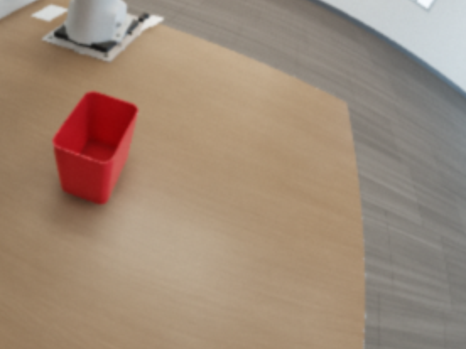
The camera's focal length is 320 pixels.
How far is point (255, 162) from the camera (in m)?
0.667
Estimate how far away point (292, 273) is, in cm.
51.9
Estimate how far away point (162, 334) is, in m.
0.399
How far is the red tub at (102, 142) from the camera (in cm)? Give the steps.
True size ≈ 17.5 cm
Edges: (72, 195), (109, 96)
Size in pixels = √((109 − 72)² + (195 − 96)²) = 106 px
Depth = focal length × true size / size in pixels = 320 × 17.5 / 106 = 52.8 cm
